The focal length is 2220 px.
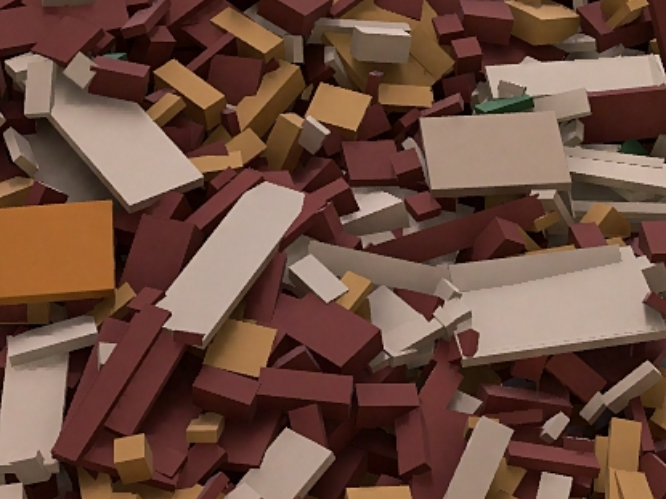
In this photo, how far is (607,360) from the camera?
397 mm

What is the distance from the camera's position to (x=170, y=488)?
0.364 metres

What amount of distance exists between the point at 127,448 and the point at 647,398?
92 millimetres

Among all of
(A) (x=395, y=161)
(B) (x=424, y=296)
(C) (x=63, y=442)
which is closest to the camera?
(C) (x=63, y=442)

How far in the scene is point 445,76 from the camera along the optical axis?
44.8cm

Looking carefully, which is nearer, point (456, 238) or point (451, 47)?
point (456, 238)

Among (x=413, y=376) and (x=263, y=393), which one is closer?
(x=263, y=393)

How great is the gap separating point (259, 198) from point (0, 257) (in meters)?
0.047

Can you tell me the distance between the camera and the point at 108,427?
36.6 cm

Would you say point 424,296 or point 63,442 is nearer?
point 63,442

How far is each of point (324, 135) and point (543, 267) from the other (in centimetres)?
5.1

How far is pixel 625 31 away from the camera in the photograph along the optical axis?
45.9 cm

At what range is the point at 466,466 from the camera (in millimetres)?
360

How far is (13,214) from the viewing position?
400mm

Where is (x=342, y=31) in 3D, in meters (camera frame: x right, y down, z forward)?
(0.002, -0.043, 0.439)

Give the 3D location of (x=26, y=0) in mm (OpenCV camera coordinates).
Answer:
(-60, -49, 434)

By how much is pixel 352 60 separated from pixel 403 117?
18 mm

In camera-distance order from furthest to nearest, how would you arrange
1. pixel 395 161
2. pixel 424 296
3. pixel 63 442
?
pixel 395 161 > pixel 424 296 > pixel 63 442

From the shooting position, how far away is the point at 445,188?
0.413 metres

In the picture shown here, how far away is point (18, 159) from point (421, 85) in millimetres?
83

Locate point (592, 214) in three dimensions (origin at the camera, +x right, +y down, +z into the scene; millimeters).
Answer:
(49, -7, 418)

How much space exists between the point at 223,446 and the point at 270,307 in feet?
0.092

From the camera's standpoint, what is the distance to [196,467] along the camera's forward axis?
1.202 feet
